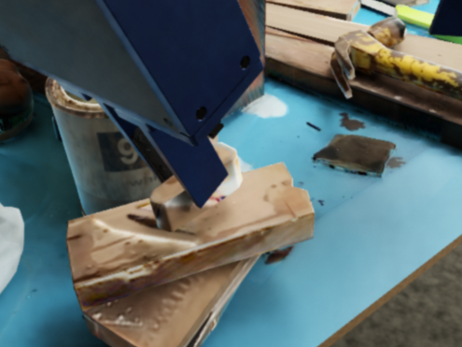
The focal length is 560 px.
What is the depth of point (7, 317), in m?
0.40
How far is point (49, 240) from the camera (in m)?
0.46
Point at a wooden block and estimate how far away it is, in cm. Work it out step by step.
Pixel: (116, 257)
Endpoints: (70, 267), (307, 193)
Apparent span = √((307 - 70)² + (267 - 193)²) = 248 px
True span ≈ 15.6 cm
Distance from the camera = focal length × true span / apparent span = 560 × 15.6 / 248 = 35.2 cm
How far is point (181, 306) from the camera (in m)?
0.33
